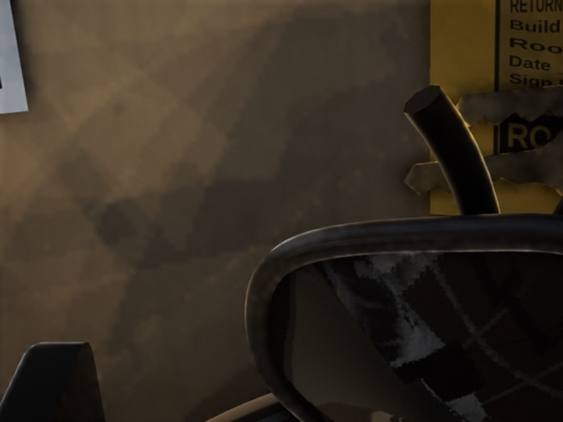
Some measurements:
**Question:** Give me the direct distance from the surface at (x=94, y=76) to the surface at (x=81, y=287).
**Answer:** 2.0 inches

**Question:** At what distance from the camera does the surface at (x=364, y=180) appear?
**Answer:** 6.7 inches

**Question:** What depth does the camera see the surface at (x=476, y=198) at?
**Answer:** 3.2 inches

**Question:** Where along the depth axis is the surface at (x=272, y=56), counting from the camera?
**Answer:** 6.3 inches

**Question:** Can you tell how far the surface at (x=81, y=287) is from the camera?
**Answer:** 6.2 inches

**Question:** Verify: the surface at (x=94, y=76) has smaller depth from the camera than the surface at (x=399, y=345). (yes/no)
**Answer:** no

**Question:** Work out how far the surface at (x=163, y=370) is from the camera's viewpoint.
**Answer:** 6.5 inches

